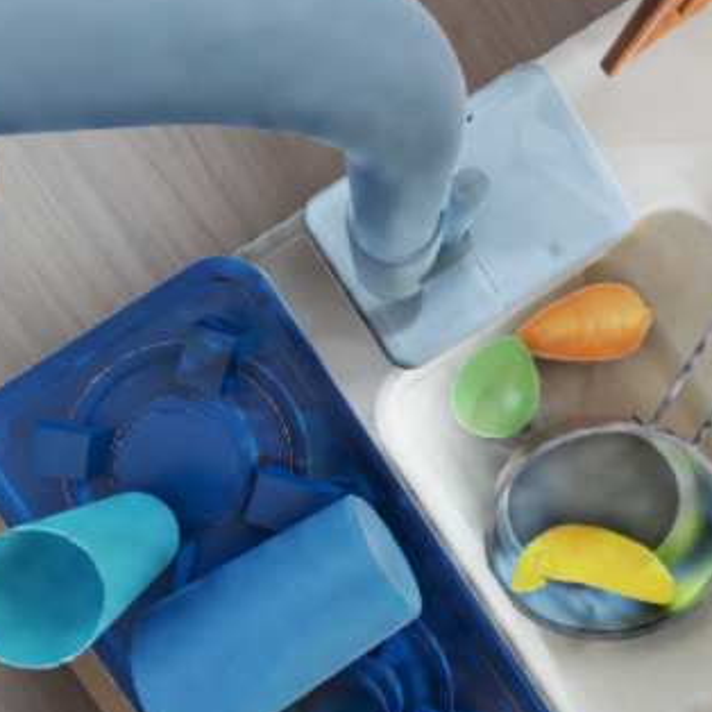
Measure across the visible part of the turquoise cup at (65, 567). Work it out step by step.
True span ≈ 2.8 cm
Opposite edges: (24, 526), (115, 617)
Span in pixels = √((115 − 24)² + (617 − 526)²) = 129 px
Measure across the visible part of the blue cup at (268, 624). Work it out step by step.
True span ≈ 4.1 cm
Opposite edges: (226, 563), (312, 687)
Span in pixels = √((312 − 226)² + (687 − 563)²) = 151 px
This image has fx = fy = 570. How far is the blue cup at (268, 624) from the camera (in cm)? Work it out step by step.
Distance = focal length × true span / span in pixels = 570 × 4.1 / 151 = 15.5 cm
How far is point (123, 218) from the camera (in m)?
0.301
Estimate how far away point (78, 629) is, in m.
0.141
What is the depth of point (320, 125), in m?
0.063
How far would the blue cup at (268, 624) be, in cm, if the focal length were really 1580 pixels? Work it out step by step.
Distance = focal length × true span / span in pixels = 1580 × 4.1 / 151 = 42.9 cm
